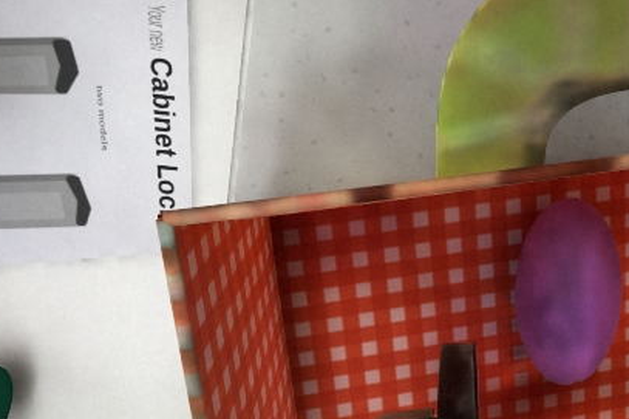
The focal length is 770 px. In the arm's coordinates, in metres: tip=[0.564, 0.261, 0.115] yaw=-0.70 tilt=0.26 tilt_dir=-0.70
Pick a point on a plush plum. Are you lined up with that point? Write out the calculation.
Plush plum: pixel (583, 306)
Going straight down, the gripper lands at: (467, 254)
Offset right in the image: about 0.020 m
Offset up in the image: about -0.002 m
Image right, in the arm's axes = (cos(yaw), sin(yaw)) = (cos(-0.70), sin(-0.70)) = (0.765, -0.644)
Image up, in the arm's axes = (-sin(yaw), cos(yaw)) = (0.644, 0.765)
Move = offset right * image right + offset up * image up = 0.020 * (0.765, -0.644) + (-0.002) * (0.644, 0.765) = (0.014, -0.014) m
Target = tip + move = (0.564, 0.261) + (0.014, -0.014) = (0.578, 0.247) m
Distance to move = sqrt(0.014^2 + (-0.014)^2) = 0.01980 m
Lined up (within 0.02 m)? 0.01980 < 0.02, so yes
